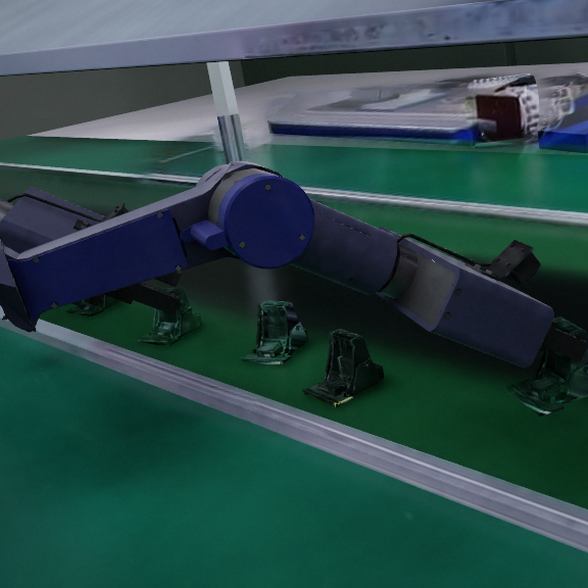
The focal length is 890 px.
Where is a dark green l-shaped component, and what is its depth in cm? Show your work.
Location: (287, 331)
Endpoints: (272, 364), (279, 301)
Size in the image = √((279 - 272)² + (364 - 301)²) = 63 px
Actual size ≈ 7.3 cm
Depth = focal length × actual size / size in the image = 890 × 7.3 / 63 = 103.1 cm
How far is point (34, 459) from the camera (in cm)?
85.0
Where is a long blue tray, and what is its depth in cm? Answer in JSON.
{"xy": [359, 120], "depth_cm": 241.1}
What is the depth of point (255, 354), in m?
1.013
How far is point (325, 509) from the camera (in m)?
0.699
